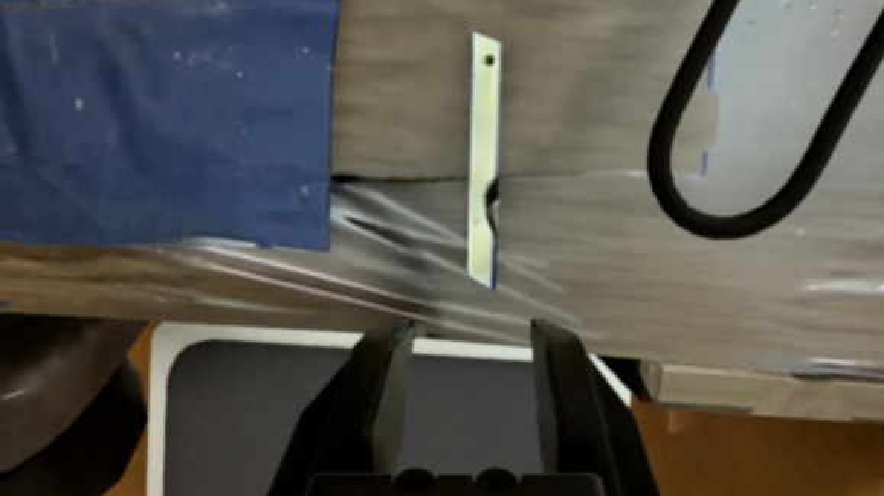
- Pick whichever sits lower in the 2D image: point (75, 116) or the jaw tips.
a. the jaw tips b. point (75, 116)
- a
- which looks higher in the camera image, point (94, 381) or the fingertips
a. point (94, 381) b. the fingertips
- b
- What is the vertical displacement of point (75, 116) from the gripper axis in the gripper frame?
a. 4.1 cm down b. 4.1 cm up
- b
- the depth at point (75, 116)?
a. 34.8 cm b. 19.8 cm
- b
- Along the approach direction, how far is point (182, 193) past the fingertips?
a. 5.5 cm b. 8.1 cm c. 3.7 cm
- a
